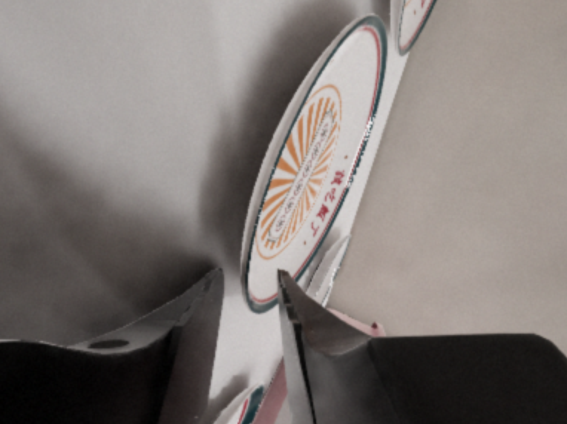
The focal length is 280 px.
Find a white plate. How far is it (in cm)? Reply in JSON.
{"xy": [279, 199], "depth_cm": 15.6}
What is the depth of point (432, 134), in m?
0.439
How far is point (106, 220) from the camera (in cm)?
7.4
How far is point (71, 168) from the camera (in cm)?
6.1
